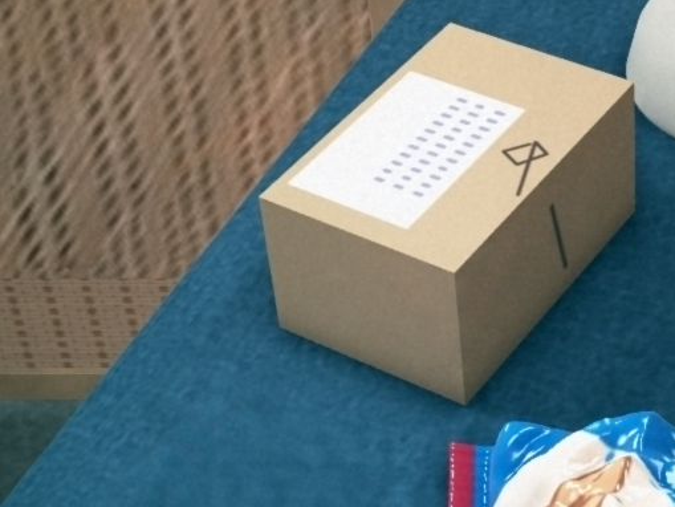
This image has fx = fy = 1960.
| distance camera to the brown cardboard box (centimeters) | 66.9 |
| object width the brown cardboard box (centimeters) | 14.0 |
